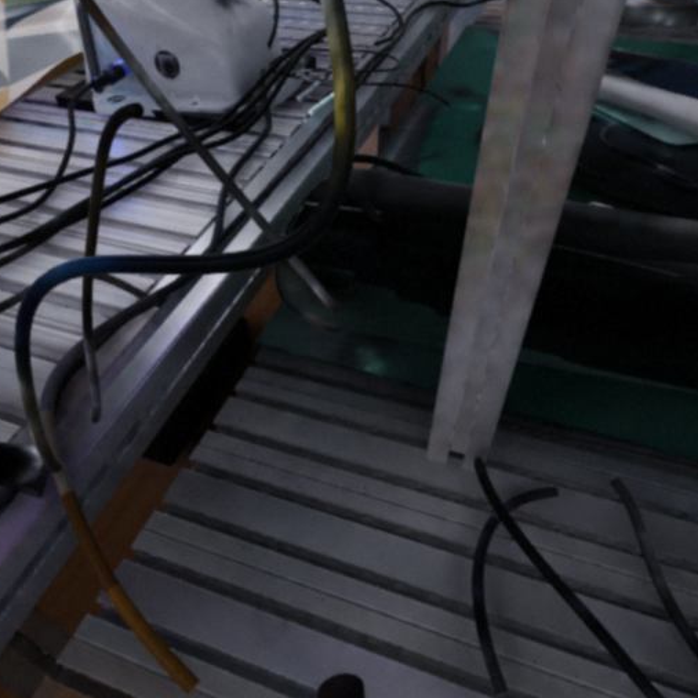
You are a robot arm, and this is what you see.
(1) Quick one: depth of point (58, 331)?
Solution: 12.4 in
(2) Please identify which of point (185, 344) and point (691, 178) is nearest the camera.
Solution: point (185, 344)
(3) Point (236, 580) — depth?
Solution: 10.2 in
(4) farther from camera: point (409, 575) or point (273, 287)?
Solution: point (273, 287)
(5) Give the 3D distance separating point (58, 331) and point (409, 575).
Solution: 9.1 in
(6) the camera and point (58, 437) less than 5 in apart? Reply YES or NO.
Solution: NO
